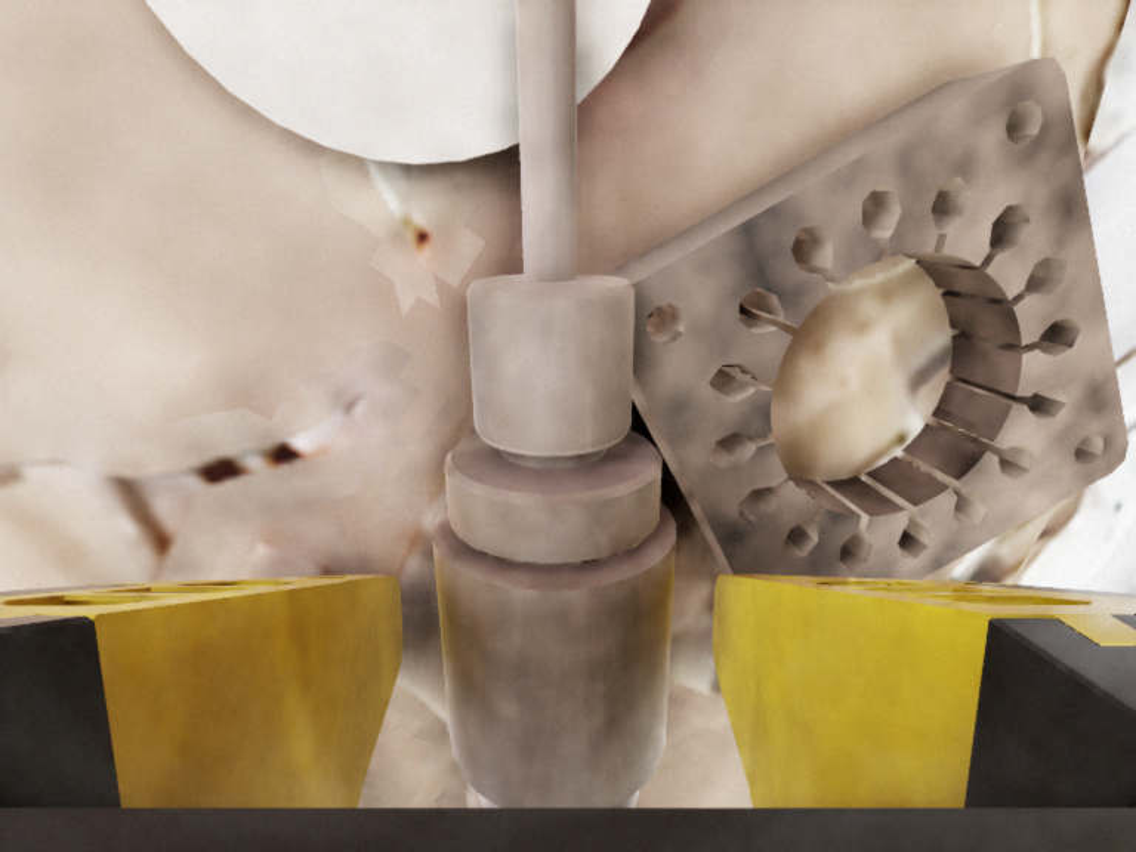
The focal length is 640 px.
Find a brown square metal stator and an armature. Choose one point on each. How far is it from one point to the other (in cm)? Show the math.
Brown square metal stator: pixel (972, 167), depth ~ 8.6 cm
Armature: pixel (548, 386), depth ~ 7.6 cm
Offset across the image ~ 6.5 cm
Depth offset = 8.6 - 7.6 = 1.0 cm
Straight-line distance = sqrt(offset across the image**2 + depth offset**2) = sqrt(6.5**2 + 1.0**2) = 6.6 cm
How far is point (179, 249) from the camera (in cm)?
8.6
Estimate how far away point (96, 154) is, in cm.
8.1
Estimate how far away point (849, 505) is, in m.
0.11
